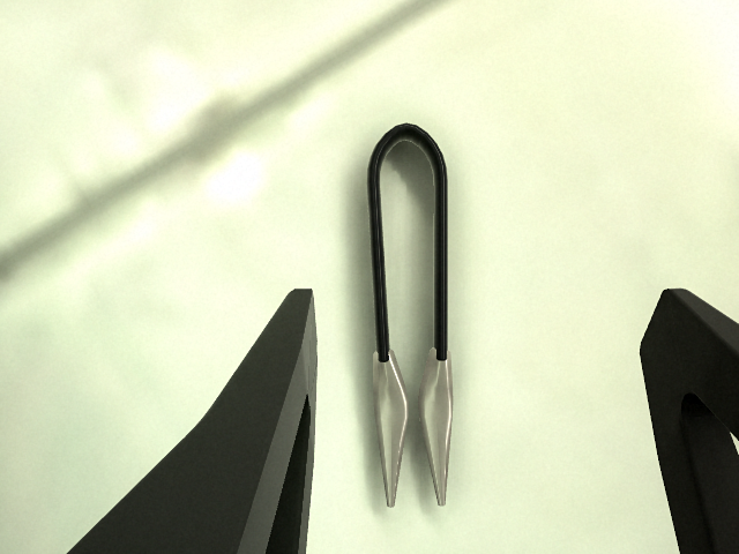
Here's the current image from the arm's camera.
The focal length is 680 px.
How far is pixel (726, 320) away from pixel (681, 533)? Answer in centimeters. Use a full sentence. In the real scene, pixel (726, 320) and pixel (681, 533) are separated by 3.1 centimetres, point to point.
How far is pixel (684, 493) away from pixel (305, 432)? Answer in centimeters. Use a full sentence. In the real scene, pixel (684, 493) and pixel (305, 432) are separated by 5.2 centimetres, point to point.
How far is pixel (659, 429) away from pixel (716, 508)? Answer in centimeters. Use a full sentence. In the real scene, pixel (659, 429) and pixel (716, 508) are separated by 1.4 centimetres, point to point.
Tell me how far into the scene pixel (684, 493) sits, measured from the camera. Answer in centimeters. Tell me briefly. Pixel (684, 493) has a depth from the camera of 9.2 centimetres.
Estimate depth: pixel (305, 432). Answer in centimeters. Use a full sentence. The distance between the camera and pixel (305, 432) comes out to 9.1 centimetres.
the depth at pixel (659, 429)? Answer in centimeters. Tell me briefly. Measured from the camera, pixel (659, 429) is 9.8 centimetres away.
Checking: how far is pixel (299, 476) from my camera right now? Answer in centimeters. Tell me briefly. The distance between the lens and pixel (299, 476) is 8.9 centimetres.
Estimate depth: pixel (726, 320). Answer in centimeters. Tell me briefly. The z-distance from the camera to pixel (726, 320) is 8.6 centimetres.
